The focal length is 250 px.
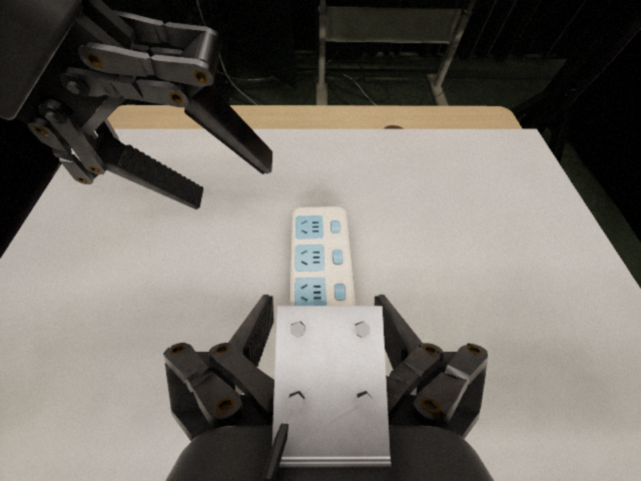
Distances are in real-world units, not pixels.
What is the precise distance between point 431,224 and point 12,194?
1591mm

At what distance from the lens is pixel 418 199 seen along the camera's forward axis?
37.1 cm

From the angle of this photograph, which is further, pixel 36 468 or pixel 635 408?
pixel 635 408

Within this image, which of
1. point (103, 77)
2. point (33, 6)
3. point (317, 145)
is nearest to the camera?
point (33, 6)

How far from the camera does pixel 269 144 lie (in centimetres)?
42.2

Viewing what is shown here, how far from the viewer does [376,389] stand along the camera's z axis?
0.06 metres

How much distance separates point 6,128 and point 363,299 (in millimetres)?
1629

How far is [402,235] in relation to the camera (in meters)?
0.34

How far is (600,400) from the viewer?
0.25 meters

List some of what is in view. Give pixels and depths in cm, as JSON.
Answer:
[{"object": "white power strip", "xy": [321, 234], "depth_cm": 30.6}]

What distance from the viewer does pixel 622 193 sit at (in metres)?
1.15

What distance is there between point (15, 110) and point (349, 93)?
169.7 cm

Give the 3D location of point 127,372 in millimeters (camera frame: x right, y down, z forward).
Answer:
(-198, 135, 259)

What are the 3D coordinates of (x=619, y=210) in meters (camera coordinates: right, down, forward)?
(1.372, -0.136, 1.159)

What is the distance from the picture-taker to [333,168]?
1.306 ft

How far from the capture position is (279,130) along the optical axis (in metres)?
0.44

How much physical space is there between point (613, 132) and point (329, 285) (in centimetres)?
171.0

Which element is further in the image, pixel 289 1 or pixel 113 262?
pixel 289 1
